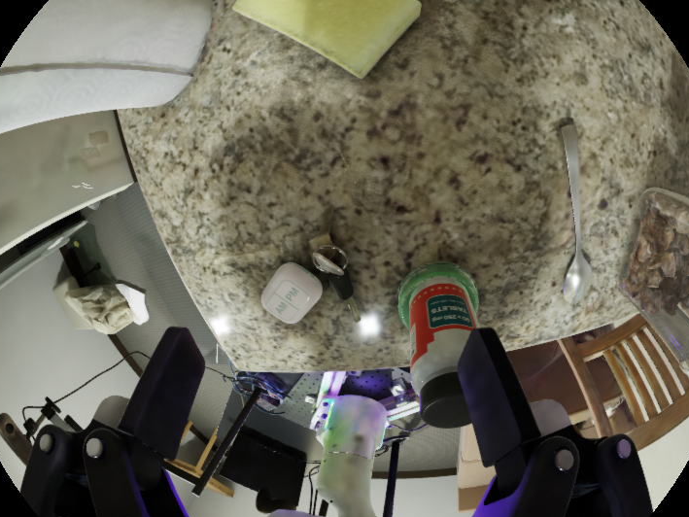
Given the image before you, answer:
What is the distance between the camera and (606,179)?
150 millimetres

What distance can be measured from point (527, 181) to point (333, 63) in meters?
0.167

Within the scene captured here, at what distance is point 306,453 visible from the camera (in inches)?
37.19

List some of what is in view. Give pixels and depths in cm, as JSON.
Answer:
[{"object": "metal spoon", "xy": [576, 277], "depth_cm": 18.2}, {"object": "wooden chair", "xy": [588, 386], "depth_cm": 43.4}, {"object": "green lid", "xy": [410, 283], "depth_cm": 21.4}, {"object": "keys", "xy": [345, 291], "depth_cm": 23.1}]

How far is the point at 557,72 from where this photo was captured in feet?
0.414

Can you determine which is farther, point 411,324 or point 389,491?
point 389,491

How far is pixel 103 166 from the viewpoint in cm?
101.4

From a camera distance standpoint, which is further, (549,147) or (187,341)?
(549,147)

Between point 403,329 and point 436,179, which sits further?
point 403,329

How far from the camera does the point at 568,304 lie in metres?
0.208

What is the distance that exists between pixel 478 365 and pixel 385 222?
154 millimetres

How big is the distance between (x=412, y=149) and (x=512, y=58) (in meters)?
0.108

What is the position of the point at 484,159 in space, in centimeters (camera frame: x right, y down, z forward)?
(10.2, -7.2, 17.2)

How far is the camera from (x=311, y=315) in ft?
0.869

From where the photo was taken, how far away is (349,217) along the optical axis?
21.2cm

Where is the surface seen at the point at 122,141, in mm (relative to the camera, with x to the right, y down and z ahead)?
(-1300, -698, 1131)

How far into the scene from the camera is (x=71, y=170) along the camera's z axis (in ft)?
2.679

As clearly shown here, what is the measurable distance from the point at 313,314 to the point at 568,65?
1.050 feet
